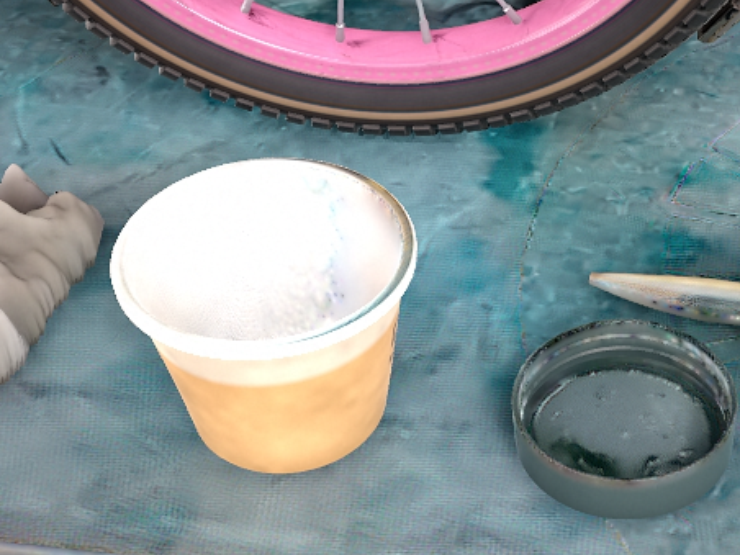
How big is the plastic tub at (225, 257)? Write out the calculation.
True size: about 12.7 cm
Edge pixels: (208, 168), (370, 433)
Apparent size = sqrt((370 - 208)^2 + (433 - 168)^2) = 311 px
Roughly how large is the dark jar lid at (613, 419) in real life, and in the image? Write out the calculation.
True size: about 8.8 cm
Edge pixels: (514, 419), (736, 419)
Apparent size = 736 - 514 = 222 px
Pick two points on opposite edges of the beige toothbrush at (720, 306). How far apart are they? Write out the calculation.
True size: about 2.0 cm
Edge pixels: (718, 324), (724, 280)
Apparent size = sqrt((724 - 718)^2 + (324 - 280)^2) = 44 px
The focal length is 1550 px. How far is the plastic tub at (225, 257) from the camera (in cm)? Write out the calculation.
Depth = focal length * true size / apparent size = 1550 * 12.7 / 311 = 63.3 cm
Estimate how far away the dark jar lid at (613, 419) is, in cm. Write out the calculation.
Depth = focal length * true size / apparent size = 1550 * 8.8 / 222 = 61.4 cm
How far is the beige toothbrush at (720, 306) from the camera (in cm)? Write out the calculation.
Depth = focal length * true size / apparent size = 1550 * 2.0 / 44 = 70.5 cm
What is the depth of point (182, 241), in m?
0.64
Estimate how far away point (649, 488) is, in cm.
59.5
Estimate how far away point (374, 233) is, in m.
0.64
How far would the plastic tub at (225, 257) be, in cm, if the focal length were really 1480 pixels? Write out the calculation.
Depth = focal length * true size / apparent size = 1480 * 12.7 / 311 = 60.4 cm
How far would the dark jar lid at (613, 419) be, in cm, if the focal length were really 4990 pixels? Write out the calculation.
Depth = focal length * true size / apparent size = 4990 * 8.8 / 222 = 197.8 cm
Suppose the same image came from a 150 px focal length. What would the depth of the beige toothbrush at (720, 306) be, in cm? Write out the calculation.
Depth = focal length * true size / apparent size = 150 * 2.0 / 44 = 6.8 cm
